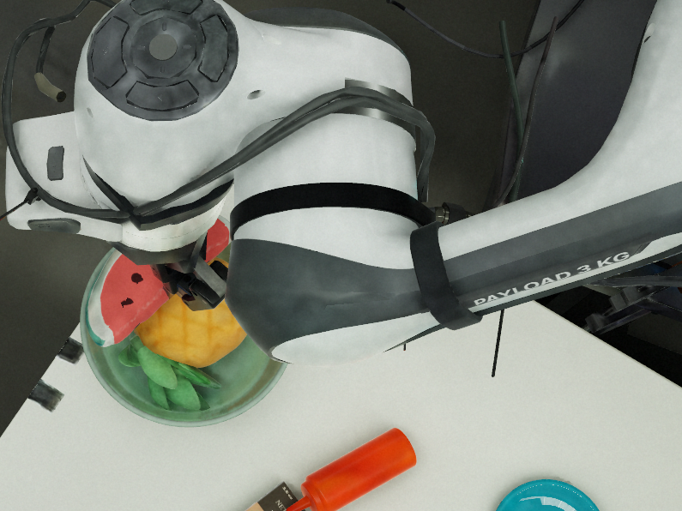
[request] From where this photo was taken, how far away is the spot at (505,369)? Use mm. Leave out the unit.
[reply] 977
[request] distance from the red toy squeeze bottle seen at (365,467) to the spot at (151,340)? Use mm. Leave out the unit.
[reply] 198
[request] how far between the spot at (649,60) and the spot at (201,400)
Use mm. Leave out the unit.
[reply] 509
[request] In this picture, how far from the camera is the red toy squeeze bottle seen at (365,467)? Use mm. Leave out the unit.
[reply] 892
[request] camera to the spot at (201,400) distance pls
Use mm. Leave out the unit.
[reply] 882
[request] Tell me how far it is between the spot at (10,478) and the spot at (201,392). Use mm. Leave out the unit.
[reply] 166
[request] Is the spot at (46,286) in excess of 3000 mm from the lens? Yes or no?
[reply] no
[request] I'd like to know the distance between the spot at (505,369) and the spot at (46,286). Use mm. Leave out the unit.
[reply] 953
